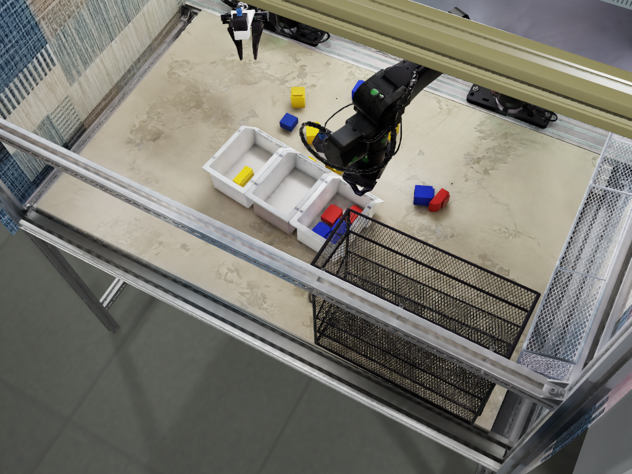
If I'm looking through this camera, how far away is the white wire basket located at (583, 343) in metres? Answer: 0.94 m
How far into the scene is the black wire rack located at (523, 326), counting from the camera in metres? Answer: 0.96 m
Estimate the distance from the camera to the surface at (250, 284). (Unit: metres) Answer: 1.44 m
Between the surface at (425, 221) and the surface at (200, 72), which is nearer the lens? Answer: The surface at (425, 221)
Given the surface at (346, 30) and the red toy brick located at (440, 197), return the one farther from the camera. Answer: The red toy brick located at (440, 197)
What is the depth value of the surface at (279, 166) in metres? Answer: 1.51 m
